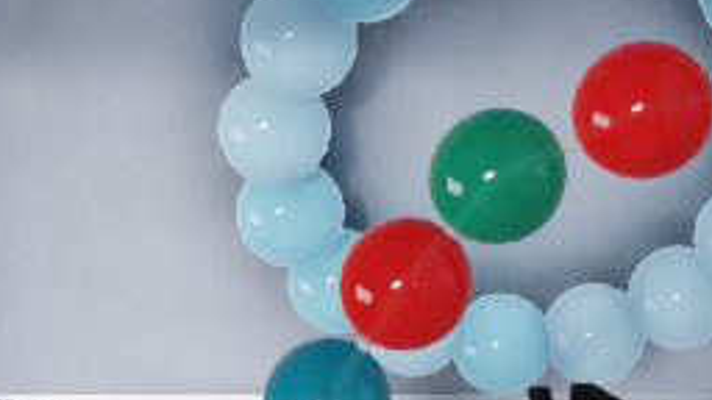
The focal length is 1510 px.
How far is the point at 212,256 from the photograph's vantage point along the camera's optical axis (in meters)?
0.183

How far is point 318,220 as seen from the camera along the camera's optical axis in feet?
0.551

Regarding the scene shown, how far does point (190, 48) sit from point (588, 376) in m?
0.061

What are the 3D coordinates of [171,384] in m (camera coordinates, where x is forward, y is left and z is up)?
(0.195, 0.024, -0.024)

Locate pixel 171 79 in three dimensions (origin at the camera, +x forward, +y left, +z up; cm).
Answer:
(17.0, 2.1, 1.3)

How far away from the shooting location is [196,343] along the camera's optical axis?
0.626 feet

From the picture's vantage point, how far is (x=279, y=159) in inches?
6.37

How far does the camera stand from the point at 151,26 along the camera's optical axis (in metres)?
0.166

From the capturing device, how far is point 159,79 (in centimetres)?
17.0

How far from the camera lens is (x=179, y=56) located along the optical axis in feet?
0.552

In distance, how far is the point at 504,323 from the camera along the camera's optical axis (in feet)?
0.587
